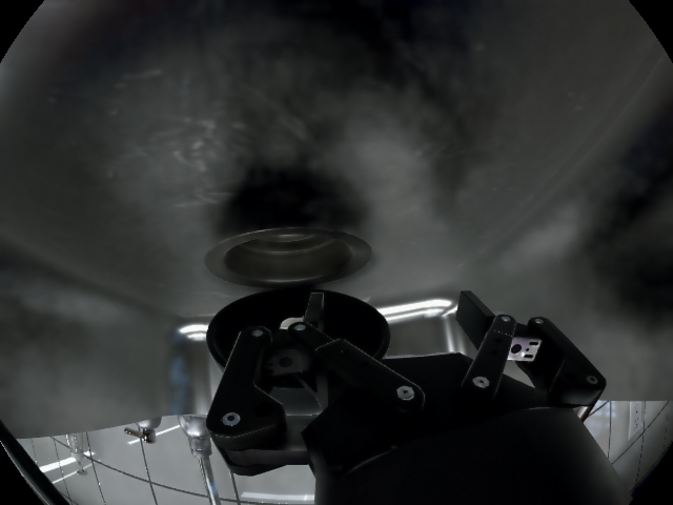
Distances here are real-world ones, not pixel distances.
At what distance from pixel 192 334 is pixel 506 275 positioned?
0.330 metres

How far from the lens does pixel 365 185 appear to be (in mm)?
94

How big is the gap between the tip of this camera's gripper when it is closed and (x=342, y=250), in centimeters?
5.3

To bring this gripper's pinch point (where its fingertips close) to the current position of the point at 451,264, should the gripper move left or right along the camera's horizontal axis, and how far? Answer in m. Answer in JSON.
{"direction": "right", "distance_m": 0.056}

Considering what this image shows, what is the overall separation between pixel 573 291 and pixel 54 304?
1.139 ft

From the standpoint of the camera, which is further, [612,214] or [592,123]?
[612,214]

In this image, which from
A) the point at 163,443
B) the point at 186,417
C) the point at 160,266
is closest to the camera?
the point at 160,266

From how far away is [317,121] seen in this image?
0.063 m

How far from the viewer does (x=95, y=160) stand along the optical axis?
0.054 metres

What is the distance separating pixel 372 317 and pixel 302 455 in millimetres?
136

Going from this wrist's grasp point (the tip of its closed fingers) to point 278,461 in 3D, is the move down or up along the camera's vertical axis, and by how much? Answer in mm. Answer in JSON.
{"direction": "down", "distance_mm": 33}

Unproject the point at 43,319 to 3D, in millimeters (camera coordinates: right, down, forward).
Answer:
(-204, 47, 99)

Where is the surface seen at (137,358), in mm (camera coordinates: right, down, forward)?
(-200, 106, 199)

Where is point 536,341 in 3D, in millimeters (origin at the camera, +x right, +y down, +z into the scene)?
(98, 44, 99)

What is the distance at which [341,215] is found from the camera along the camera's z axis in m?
0.114

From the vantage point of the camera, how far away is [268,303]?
215 millimetres

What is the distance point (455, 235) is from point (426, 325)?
167 mm

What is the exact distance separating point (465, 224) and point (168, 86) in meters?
0.140

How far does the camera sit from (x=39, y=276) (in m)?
0.095

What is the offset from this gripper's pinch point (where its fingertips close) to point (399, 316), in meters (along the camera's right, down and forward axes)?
(0.034, 0.040, 0.113)

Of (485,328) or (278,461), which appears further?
(485,328)

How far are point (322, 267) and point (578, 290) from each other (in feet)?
0.612

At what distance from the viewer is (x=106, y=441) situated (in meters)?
0.314

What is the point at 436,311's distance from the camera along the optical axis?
280mm

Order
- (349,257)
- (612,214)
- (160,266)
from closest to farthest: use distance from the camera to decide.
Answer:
(612,214), (160,266), (349,257)

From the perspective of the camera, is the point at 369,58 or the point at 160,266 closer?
the point at 369,58

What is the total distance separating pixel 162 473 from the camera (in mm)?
304
